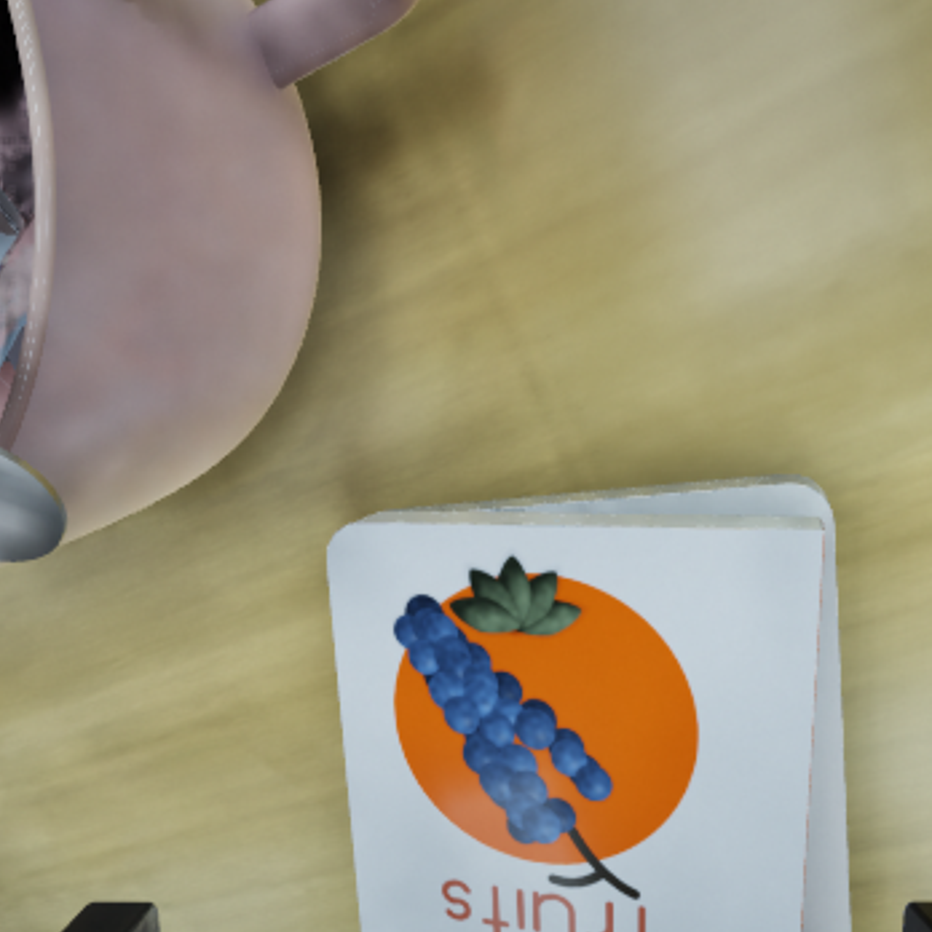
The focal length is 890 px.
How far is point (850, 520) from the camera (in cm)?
16.6
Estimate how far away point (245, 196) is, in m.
0.13
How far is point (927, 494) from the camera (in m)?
0.16
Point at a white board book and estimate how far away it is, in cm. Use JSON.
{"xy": [507, 705], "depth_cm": 16.7}
